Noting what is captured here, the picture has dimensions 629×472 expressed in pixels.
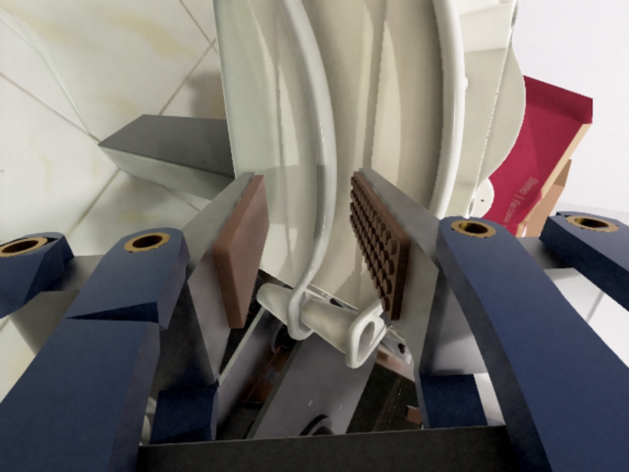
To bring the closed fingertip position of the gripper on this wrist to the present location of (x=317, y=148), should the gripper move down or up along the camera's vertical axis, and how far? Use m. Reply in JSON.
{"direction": "up", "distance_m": 0.027}

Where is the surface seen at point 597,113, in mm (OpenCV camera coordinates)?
(1076, -466, 1065)

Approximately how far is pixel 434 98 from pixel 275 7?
8.6 cm

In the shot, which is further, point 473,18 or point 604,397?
point 473,18

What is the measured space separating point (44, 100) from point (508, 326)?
60.7 centimetres

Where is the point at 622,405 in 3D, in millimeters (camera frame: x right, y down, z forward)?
(20, 11, 18)

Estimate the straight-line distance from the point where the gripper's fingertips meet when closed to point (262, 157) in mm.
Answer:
88

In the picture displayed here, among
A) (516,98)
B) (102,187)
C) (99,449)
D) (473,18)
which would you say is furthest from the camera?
(102,187)

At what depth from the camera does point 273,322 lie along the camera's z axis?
532mm

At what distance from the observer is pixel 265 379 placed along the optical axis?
0.560 metres

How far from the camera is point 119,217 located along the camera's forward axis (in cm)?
53.3

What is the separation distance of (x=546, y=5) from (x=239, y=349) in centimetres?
129.0

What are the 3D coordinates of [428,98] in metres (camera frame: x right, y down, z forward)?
(0.043, -0.052, 0.106)

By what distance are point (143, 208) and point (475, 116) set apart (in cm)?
60.7

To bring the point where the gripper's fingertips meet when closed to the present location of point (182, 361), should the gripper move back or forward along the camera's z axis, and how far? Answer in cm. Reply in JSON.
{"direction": "back", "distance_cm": 5.6}

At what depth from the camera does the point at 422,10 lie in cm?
9.8

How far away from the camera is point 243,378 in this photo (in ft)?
1.642

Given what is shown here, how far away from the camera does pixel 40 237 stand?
4.4cm

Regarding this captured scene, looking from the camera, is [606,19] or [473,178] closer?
[473,178]

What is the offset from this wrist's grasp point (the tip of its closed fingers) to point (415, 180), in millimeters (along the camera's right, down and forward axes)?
(45, -11, 17)

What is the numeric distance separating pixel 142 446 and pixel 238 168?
7.58 inches

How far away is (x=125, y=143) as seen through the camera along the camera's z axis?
0.438 meters

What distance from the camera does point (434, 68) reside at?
0.101 m

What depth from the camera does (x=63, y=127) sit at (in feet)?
1.435

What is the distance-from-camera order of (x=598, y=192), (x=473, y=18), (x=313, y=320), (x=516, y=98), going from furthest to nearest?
(x=598, y=192) > (x=516, y=98) > (x=473, y=18) > (x=313, y=320)

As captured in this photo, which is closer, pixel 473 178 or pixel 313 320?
pixel 313 320
